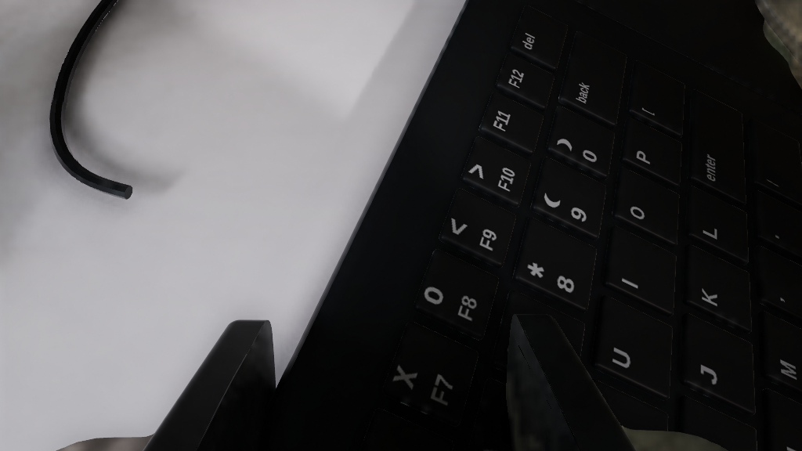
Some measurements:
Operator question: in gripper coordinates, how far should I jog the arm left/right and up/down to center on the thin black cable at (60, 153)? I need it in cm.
7.3 centimetres left, 2.9 centimetres up

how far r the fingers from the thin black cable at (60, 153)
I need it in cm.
About 8.7 centimetres

